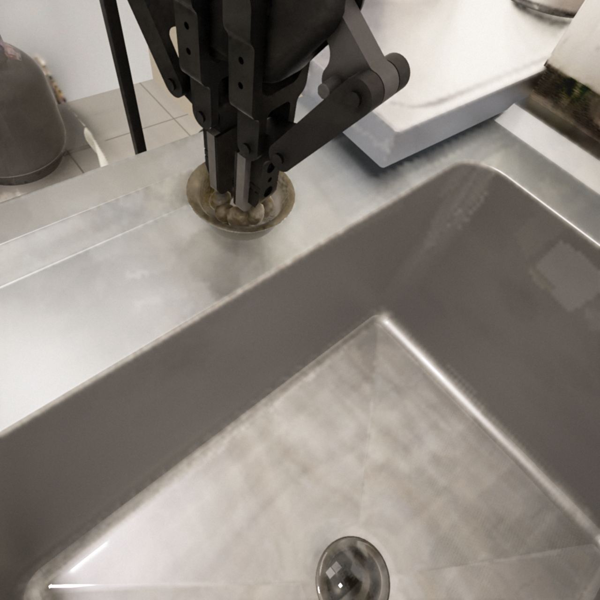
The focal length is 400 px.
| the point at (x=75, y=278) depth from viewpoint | 21.8 cm |
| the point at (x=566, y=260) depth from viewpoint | 32.5 cm |
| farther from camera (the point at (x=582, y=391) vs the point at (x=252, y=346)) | The point at (x=582, y=391) |
